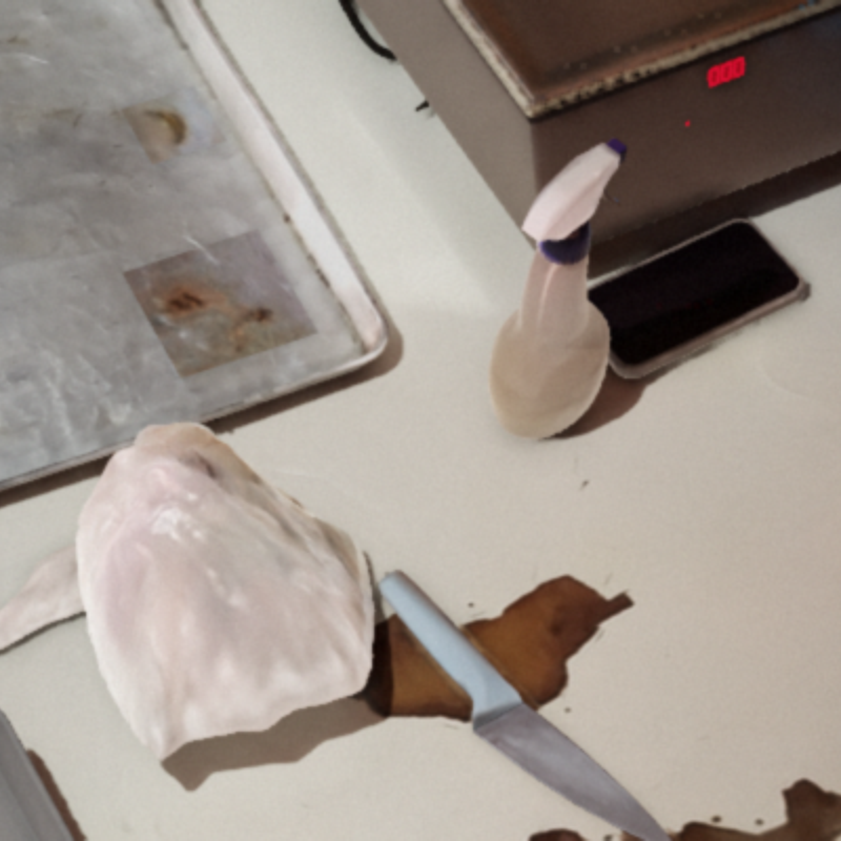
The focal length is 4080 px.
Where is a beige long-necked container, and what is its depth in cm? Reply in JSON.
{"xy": [564, 362], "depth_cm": 261.1}
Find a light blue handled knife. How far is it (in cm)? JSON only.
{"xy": [486, 684], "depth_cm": 252.5}
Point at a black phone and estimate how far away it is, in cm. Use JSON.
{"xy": [728, 289], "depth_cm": 272.8}
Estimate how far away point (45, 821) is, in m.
2.413
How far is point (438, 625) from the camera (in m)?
2.550
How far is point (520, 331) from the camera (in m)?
2.611
